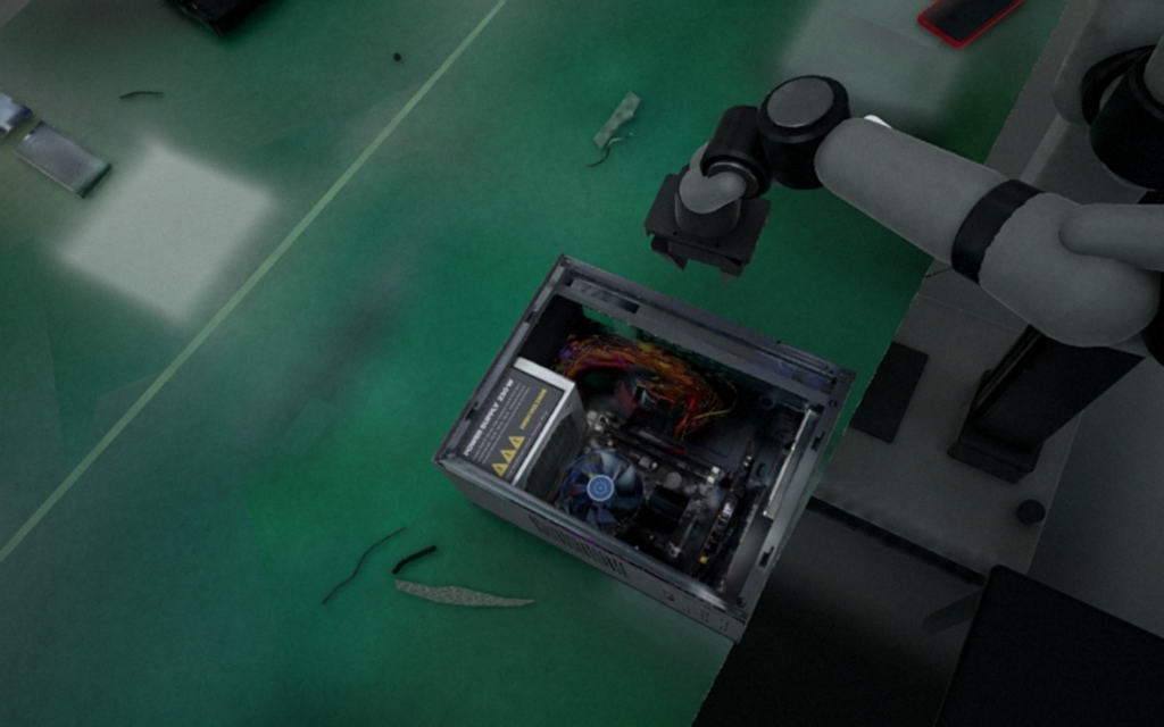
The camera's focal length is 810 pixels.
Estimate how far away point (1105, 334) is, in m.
0.440
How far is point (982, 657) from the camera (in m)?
1.122
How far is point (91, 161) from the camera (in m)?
1.299
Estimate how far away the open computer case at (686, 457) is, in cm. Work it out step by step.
True size ~ 34.6 cm
Endpoints: (487, 369), (799, 507)
Size in pixels = sqrt((799 - 487)**2 + (507 - 369)**2) = 341 px
Distance = focal length * true size / size in pixels = 810 * 34.6 / 341 = 82.2 cm
